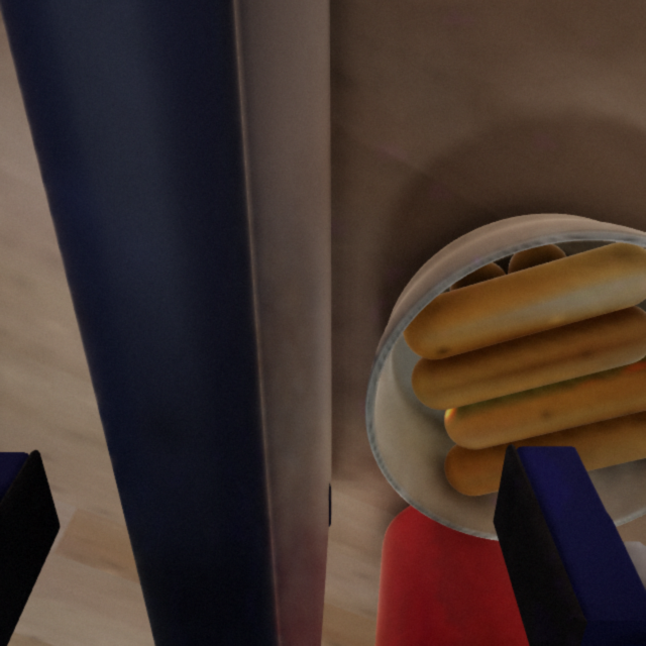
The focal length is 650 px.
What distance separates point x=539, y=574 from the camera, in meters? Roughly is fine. about 0.09 m
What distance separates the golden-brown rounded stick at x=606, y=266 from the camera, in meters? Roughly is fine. about 0.18 m
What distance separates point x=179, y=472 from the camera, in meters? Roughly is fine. about 0.08 m
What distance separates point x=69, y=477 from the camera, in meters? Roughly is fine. about 0.27 m
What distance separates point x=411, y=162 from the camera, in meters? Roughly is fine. about 0.21 m
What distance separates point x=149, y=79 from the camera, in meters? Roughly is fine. about 0.05 m
